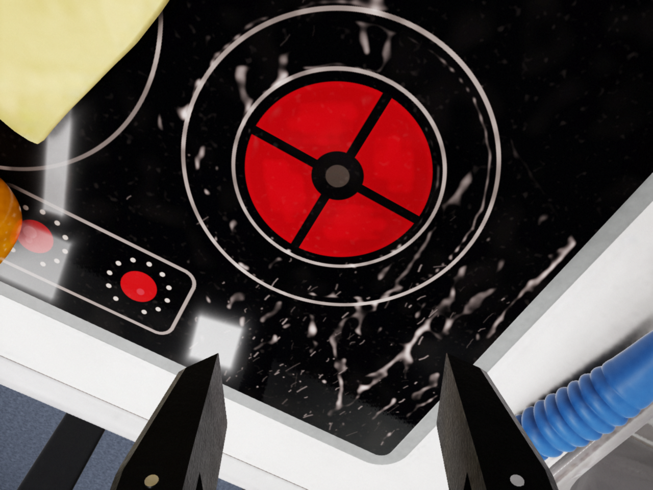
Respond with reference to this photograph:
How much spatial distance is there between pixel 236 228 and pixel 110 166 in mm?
43

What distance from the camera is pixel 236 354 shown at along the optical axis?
213mm

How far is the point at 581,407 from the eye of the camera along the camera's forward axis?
7.64 inches

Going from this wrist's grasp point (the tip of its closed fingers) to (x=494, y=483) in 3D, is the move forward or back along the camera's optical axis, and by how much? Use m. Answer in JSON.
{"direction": "back", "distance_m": 0.040}

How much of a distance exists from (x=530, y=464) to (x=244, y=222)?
11.1 cm

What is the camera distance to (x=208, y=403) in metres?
0.129

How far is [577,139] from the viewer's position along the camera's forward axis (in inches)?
6.39

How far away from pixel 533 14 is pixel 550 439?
14.2 cm

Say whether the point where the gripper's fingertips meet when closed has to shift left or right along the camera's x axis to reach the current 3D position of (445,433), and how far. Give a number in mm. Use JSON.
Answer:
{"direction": "right", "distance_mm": 28}

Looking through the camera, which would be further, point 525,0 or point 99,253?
point 99,253

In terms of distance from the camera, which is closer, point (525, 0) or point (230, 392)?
point (525, 0)

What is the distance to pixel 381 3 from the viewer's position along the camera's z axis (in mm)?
149

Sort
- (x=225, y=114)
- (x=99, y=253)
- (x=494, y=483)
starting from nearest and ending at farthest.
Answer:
(x=494, y=483), (x=225, y=114), (x=99, y=253)

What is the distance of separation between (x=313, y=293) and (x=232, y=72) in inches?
3.02

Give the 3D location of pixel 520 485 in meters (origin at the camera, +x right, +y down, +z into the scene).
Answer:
(0.035, 0.044, 0.105)

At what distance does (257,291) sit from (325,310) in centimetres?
2.4

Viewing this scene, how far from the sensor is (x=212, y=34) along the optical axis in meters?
0.157

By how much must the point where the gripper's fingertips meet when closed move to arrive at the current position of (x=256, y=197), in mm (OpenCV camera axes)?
(-23, -52, 34)

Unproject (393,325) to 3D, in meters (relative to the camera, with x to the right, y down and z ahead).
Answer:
(0.023, 0.028, 0.200)

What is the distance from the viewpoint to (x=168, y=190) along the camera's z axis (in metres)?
0.182

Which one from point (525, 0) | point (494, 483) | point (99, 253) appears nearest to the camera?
point (494, 483)

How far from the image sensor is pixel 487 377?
13.3 centimetres

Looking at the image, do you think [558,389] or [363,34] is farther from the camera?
[558,389]

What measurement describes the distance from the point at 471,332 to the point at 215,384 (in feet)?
0.323

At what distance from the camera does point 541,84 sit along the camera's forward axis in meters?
0.156

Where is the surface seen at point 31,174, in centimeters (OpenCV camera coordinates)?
(-9.4, -2.2, 18.3)

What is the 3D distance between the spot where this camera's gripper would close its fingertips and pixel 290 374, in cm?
7.1
